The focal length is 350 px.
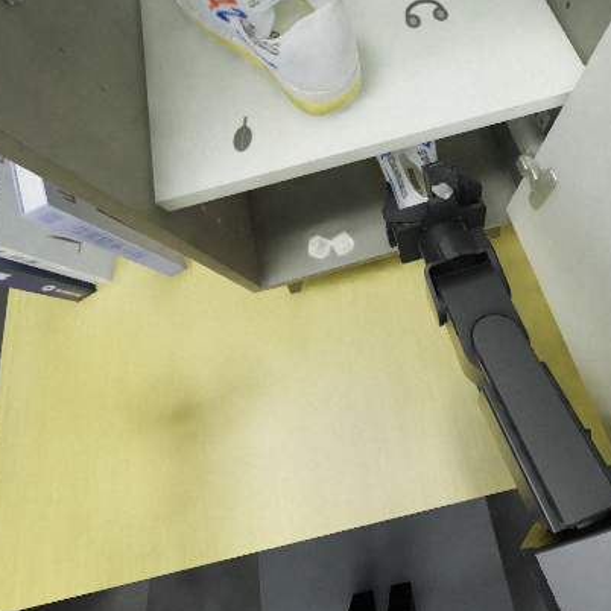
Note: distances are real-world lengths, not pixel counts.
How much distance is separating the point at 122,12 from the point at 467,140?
40.7cm

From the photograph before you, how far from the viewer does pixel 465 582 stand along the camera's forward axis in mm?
870

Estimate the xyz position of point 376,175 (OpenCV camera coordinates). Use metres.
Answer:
(0.113, -0.196, 0.468)

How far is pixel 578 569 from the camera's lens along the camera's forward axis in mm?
200

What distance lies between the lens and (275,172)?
0.283 meters

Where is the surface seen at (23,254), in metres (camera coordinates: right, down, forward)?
(-0.358, -0.090, 0.596)

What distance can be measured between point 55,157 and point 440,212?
0.286 metres

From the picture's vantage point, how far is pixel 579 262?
272 mm

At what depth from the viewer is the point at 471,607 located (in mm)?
859

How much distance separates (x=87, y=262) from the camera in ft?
2.246

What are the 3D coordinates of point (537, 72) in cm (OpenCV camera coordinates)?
(19.5, -19.8, 22.5)

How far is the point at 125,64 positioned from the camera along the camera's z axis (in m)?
0.314

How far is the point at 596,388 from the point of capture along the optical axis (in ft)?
1.042

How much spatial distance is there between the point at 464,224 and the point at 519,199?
91mm

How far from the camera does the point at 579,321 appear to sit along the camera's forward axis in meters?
0.307
